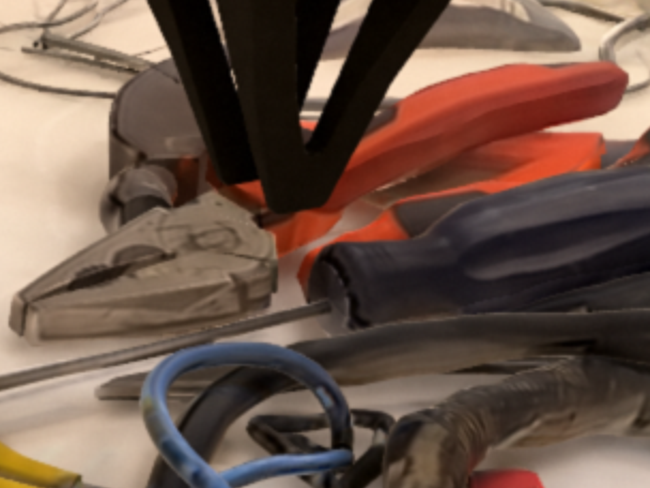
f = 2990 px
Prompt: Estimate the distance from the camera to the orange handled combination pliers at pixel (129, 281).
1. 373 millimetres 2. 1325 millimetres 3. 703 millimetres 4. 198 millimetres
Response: 3.

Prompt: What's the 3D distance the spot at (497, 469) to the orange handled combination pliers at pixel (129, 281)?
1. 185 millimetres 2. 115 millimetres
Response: 2.

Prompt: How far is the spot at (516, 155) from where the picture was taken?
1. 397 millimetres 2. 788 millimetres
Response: 2.

